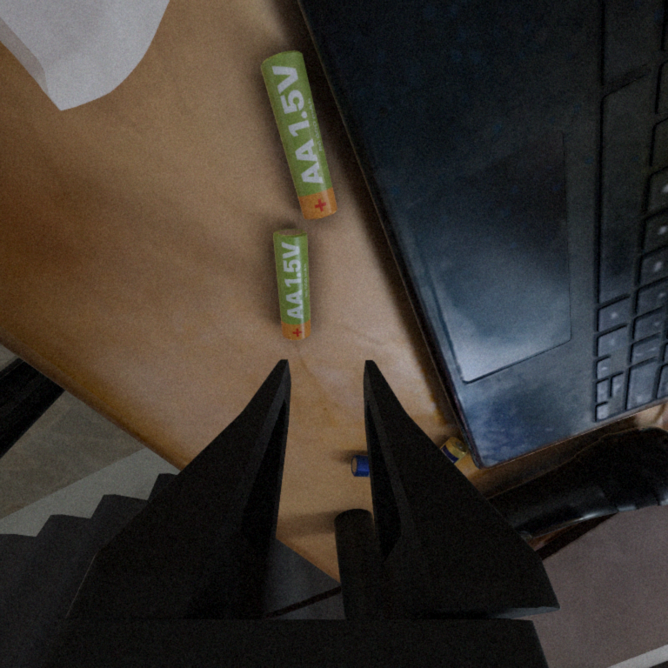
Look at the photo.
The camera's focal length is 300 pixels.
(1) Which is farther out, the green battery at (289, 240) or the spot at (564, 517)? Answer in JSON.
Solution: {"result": "spot at (564, 517)"}
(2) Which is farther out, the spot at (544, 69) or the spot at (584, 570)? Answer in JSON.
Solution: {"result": "spot at (584, 570)"}
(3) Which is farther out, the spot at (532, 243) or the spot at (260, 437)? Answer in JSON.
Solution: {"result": "spot at (532, 243)"}
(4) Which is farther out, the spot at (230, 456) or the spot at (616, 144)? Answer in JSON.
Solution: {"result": "spot at (616, 144)"}
